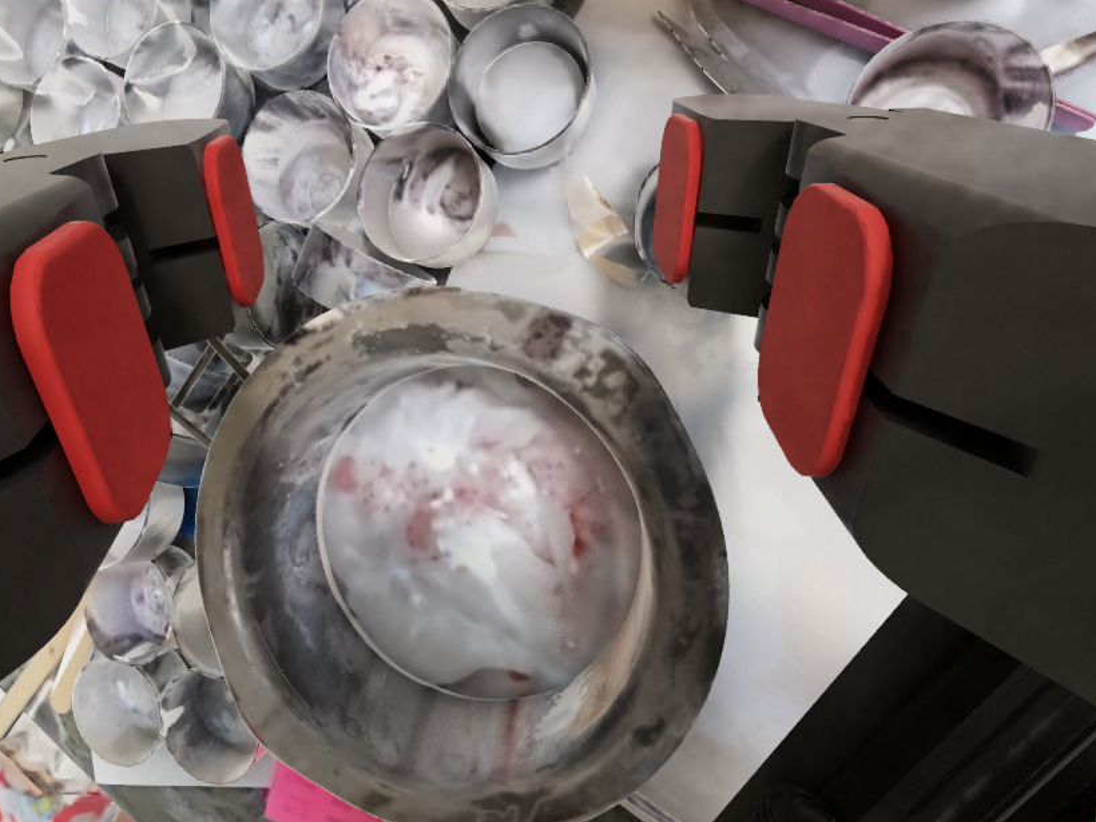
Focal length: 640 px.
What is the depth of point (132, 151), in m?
0.114
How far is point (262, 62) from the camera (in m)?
0.228
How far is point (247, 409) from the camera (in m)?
0.177
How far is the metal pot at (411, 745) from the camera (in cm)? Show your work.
Physical span: about 14.2 cm
Edge pixels: (195, 554), (727, 554)
Span in the image = 727 - 195 = 532 px
Depth = focal length * physical span / span in the image = 640 * 14.2 / 532 = 17.1 cm
